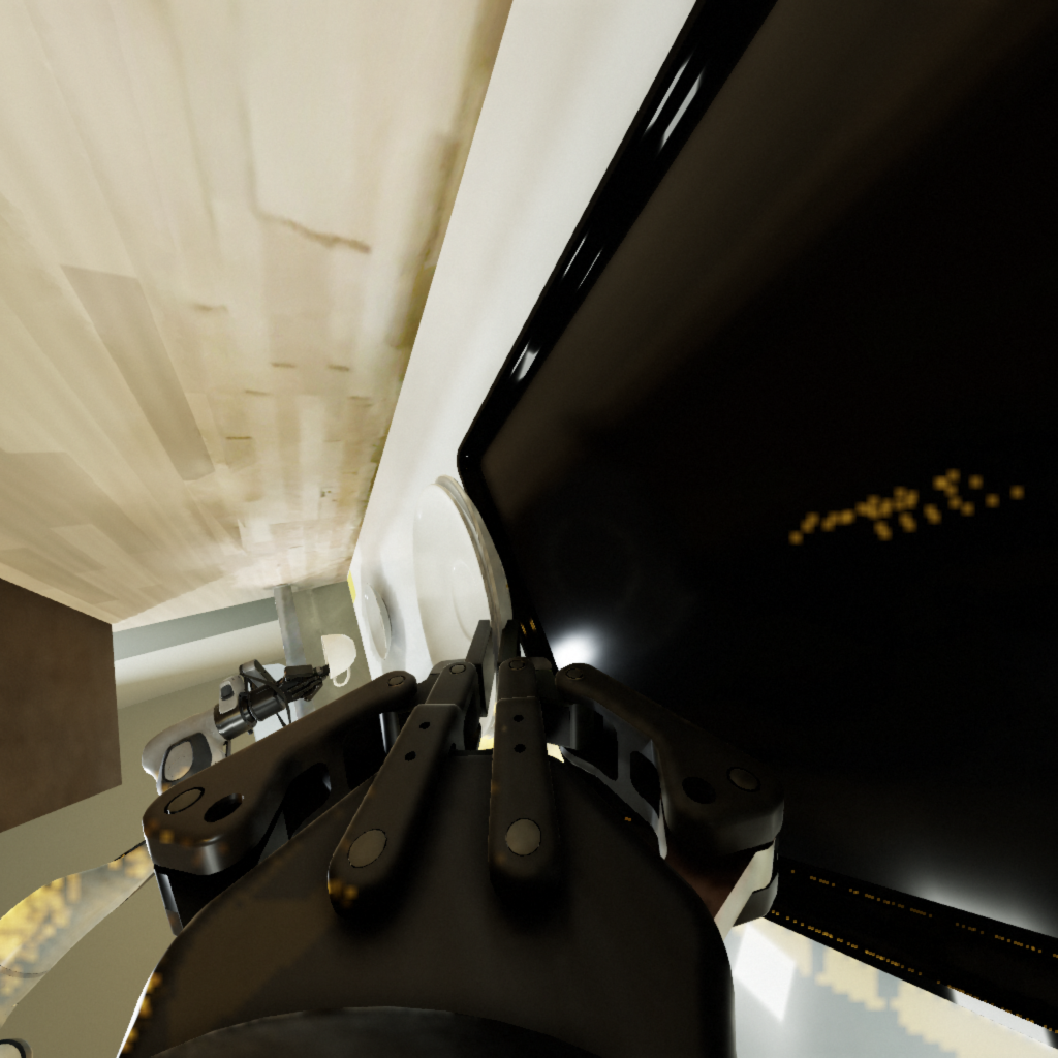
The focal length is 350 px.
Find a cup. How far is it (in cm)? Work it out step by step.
Location: (333, 647)
Edge pixels: (336, 634), (346, 682)
Apparent size = √((346 - 336)² + (682 - 634)²) = 49 px
Real size ≈ 12.5 cm
Distance from the camera = focal length · real size / apparent size = 350 · 12.5 / 49 = 89.3 cm
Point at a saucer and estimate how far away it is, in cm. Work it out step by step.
Location: (373, 600)
Edge pixels: (370, 584), (387, 653)
Apparent size = √((387 - 370)² + (653 - 584)²) = 71 px
Real size ≈ 14.3 cm
Distance from the camera = focal length · real size / apparent size = 350 · 14.3 / 71 = 70.5 cm
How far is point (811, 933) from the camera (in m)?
0.128
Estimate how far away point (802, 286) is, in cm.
11.1
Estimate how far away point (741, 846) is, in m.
0.064
